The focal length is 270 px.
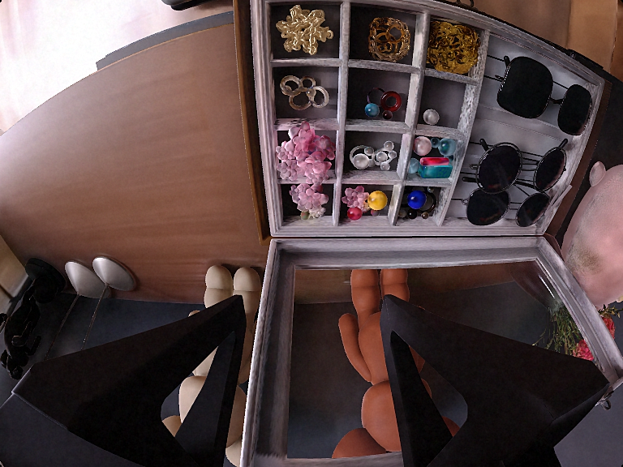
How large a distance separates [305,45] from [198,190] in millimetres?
204

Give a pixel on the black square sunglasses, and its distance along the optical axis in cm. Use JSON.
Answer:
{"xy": [522, 91], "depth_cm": 14.1}

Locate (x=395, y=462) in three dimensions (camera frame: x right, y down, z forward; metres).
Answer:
(0.047, 0.127, 0.105)

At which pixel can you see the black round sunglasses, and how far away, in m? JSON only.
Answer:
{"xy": [496, 169], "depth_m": 0.187}

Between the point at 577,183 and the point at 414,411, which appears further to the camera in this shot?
the point at 577,183

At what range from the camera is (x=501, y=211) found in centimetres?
21.8

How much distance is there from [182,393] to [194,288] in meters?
0.206

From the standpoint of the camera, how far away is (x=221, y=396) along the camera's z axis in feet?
0.225

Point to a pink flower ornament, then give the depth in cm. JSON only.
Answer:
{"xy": [302, 145], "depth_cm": 17.8}

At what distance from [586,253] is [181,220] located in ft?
2.032

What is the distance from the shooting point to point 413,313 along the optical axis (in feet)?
0.223

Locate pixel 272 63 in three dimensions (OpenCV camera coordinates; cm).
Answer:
(-2.5, -11.0, 14.8)

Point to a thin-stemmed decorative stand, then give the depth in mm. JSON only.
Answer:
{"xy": [112, 268], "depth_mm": 370}

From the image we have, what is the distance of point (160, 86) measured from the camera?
0.204m

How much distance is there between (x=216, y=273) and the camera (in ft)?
1.140

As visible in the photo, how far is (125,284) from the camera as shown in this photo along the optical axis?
39.6cm

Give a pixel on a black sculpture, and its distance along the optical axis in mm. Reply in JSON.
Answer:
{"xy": [47, 274], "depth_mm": 388}

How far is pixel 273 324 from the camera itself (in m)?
0.184

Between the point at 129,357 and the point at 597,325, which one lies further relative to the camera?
the point at 597,325

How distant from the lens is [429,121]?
0.176 m

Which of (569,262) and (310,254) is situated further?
(569,262)

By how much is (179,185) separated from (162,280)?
0.672 feet
